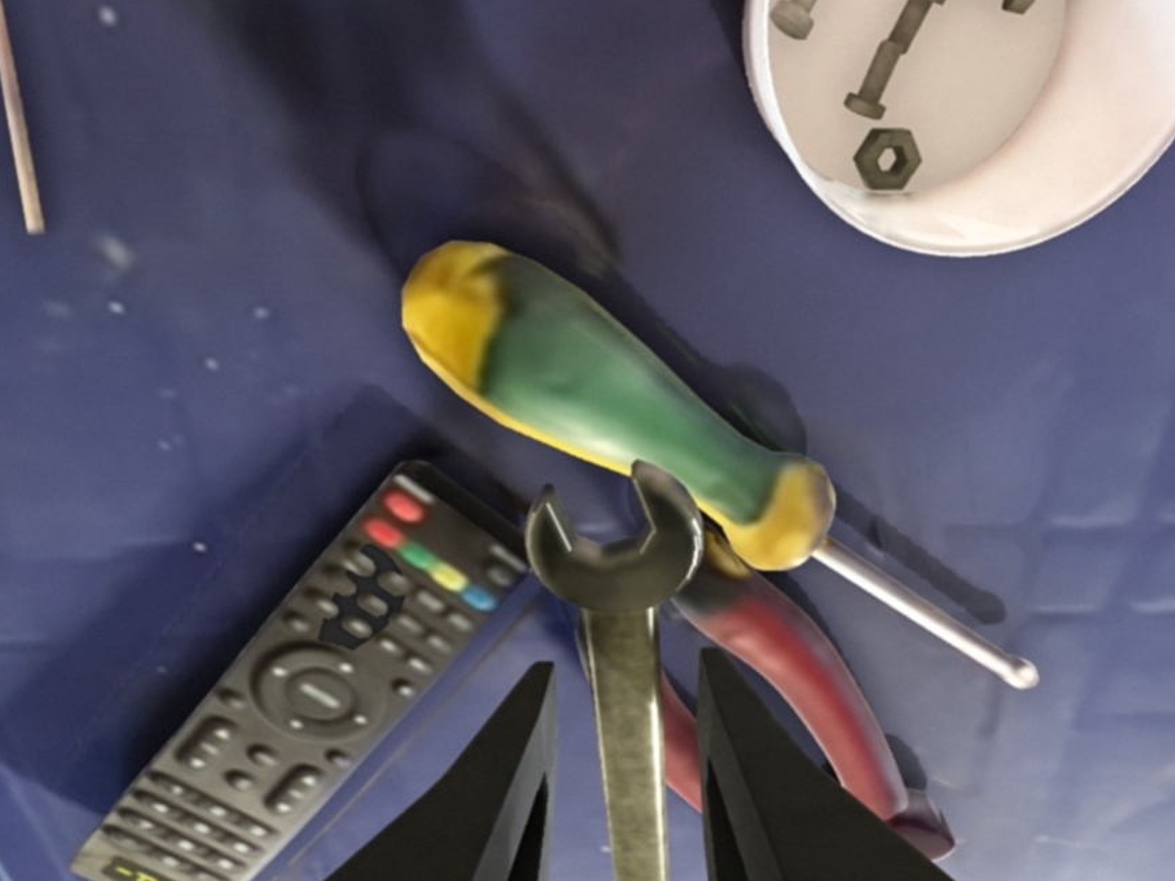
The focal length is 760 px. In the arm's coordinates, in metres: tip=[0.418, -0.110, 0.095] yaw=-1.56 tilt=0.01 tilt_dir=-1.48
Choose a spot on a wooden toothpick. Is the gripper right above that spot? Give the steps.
Wooden toothpick: pixel (4, 59)
Going straight down, the gripper lands at: (624, 455)
Gap right in the image: about -0.111 m
Gap up in the image: about 0.081 m
Image right, in the arm's axes = (cos(yaw), sin(yaw)) = (cos(-1.56), sin(-1.56)) = (0.011, -1.000)
Image up, in the arm's axes = (-sin(yaw), cos(yaw)) = (1.000, 0.011)
Move = gap right * image right + gap up * image up = -0.111 * (0.011, -1.000) + 0.081 * (1.000, 0.011) = (0.080, 0.112) m
Target = tip + move = (0.418, -0.110) + (0.080, 0.112) = (0.498, 0.002) m
Length of the move = sqrt(0.080^2 + 0.112^2) = 0.138 m
Lined up (within 0.02 m)? 0.138 >= 0.02, so no
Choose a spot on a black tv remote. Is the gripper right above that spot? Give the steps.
Black tv remote: pixel (205, 790)
Going straight down, the gripper lands at: (624, 455)
Gap right in the image: about -0.112 m
Gap up in the image: about -0.092 m
Image right, in the arm's axes = (cos(yaw), sin(yaw)) = (cos(-1.56), sin(-1.56)) = (0.011, -1.000)
Image up, in the arm's axes = (-sin(yaw), cos(yaw)) = (1.000, 0.011)
Move = gap right * image right + gap up * image up = -0.112 * (0.011, -1.000) + (-0.092) * (1.000, 0.011) = (-0.093, 0.111) m
Target = tip + move = (0.418, -0.110) + (-0.093, 0.111) = (0.325, 0.001) m
Length of the move = sqrt((-0.093)^2 + 0.111^2) = 0.145 m
Lined up (within 0.02 m)? 0.145 >= 0.02, so no
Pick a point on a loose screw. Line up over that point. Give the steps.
Loose screw: pixel (789, 13)
Going straight down, the gripper lands at: (624, 455)
Gap right in the image: about 0.028 m
Gap up in the image: about 0.091 m
Image right, in the arm's axes = (cos(yaw), sin(yaw)) = (cos(-1.56), sin(-1.56)) = (0.011, -1.000)
Image up, in the arm's axes = (-sin(yaw), cos(yaw)) = (1.000, 0.011)
Move = gap right * image right + gap up * image up = 0.028 * (0.011, -1.000) + 0.091 * (1.000, 0.011) = (0.091, -0.027) m
Target = tip + move = (0.418, -0.110) + (0.091, -0.027) = (0.509, -0.137) m
Length of the move = sqrt(0.091^2 + (-0.027)^2) = 0.095 m
Already lined up (within 0.02 m)? 0.095 >= 0.02, so no
